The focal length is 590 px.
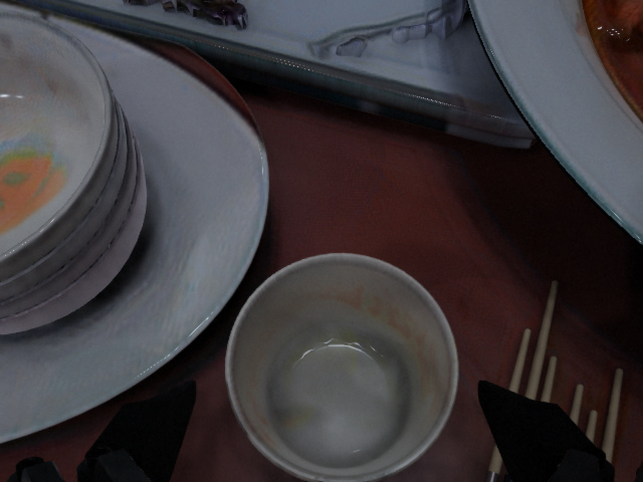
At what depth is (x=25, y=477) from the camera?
10.9 cm

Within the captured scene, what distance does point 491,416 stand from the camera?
0.579 ft

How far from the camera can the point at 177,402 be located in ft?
0.546

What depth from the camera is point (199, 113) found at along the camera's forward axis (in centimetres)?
27.3

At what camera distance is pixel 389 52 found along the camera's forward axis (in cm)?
28.5

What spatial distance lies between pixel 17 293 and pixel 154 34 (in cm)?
15.2

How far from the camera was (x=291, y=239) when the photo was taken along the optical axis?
0.275m

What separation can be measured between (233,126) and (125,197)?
0.075 meters

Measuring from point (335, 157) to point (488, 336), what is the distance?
0.114 m

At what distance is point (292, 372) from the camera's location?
24.2cm

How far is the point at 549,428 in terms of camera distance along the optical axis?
144mm

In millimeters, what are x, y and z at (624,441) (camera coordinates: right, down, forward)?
(122, 81, 237)

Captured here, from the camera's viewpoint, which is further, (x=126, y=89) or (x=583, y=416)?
(x=126, y=89)

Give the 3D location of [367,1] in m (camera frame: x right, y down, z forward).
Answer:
(0.023, -0.123, 0.300)

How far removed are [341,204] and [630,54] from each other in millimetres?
142

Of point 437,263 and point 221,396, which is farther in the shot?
point 437,263

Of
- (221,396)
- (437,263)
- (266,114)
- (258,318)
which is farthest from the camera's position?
(266,114)
